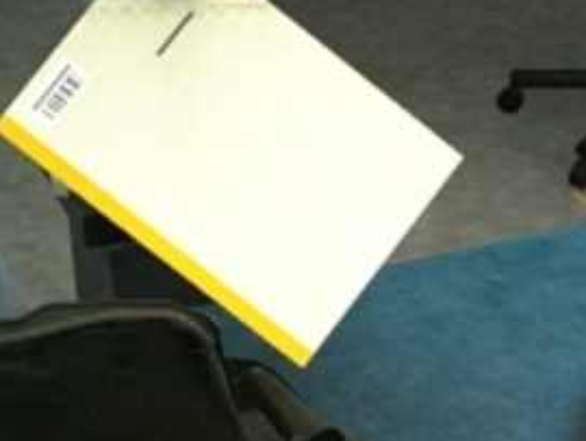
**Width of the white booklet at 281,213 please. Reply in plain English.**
I'd estimate 14.5 cm.

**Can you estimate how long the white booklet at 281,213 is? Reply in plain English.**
It's about 20.7 cm long.

